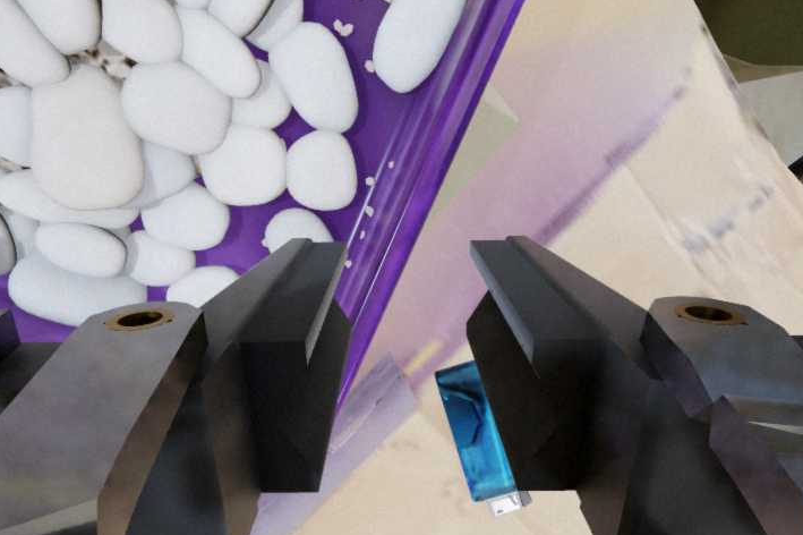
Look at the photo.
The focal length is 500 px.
Depth of the pebble at pixel column 78, row 152 from the viewer? Give it in cm. Reply in plain English. 15.4 centimeters.
Work out how long the pebble at pixel column 78, row 152 is. Give it in cm. Reply in plain English. 4.5 centimeters end to end.
